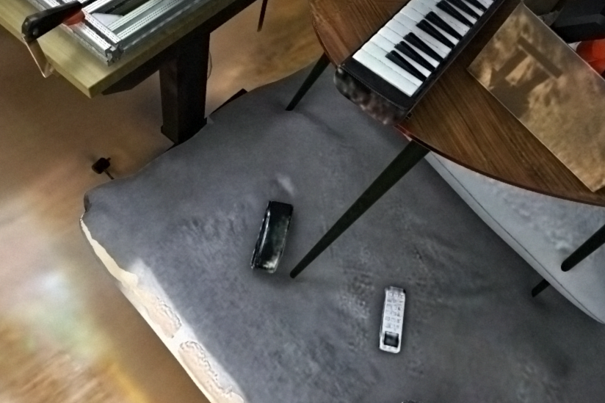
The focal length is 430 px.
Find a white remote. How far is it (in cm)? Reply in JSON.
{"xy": [393, 314], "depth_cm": 93.7}
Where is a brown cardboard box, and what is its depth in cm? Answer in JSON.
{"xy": [531, 80], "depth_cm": 53.2}
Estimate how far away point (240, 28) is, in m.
1.87
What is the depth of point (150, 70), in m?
0.82
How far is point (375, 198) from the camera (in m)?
0.71
